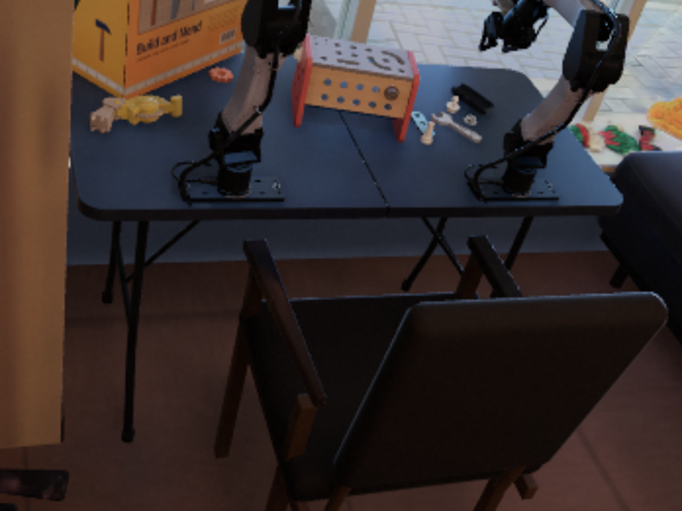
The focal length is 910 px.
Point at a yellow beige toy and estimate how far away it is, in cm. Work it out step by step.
Position in the image: (149, 104)
Edges: (90, 116), (182, 110)
Apparent span = √((182 - 90)² + (116 - 110)²) = 92 px
Real span ≈ 19.0 cm
Distance = focal length × real span / apparent span = 910 × 19.0 / 92 = 187.9 cm
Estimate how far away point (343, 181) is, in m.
1.851
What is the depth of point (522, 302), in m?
1.287
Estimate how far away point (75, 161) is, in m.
1.713
